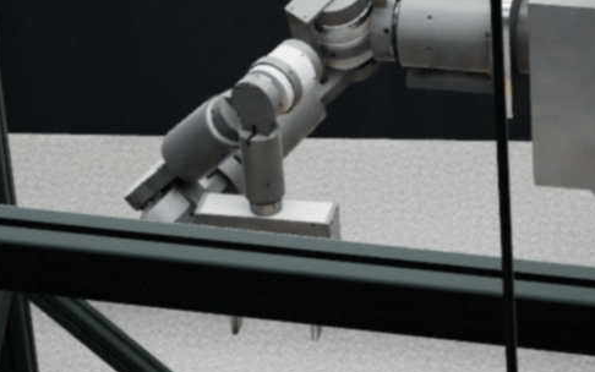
### Quick one: depth of pixel (490,88), in centimeters?
442

### If you stretched a string from pixel (61,214) straight to pixel (358,181), how long would it be, in centimeters?
335

### Report the depth value at pixel (278,74). Give it in centimeters.
419

### How far off is pixel (280,122) from pixel (490,88), in centimeters?
25

